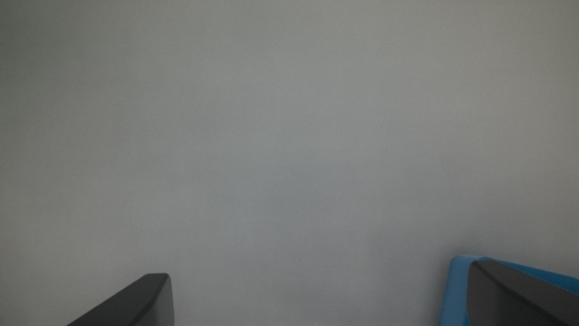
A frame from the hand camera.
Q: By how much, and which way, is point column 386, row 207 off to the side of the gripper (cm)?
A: right 2.4
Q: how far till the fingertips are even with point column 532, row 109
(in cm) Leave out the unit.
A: 7.3
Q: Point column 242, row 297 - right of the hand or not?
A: Nope.
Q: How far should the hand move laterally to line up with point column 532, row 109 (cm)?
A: right 6.6
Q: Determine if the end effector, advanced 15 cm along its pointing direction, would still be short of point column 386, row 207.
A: Nope.
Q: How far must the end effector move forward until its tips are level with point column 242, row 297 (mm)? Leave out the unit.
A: 53
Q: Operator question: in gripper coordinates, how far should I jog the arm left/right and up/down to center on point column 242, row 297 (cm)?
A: left 1.6 and down 3.0
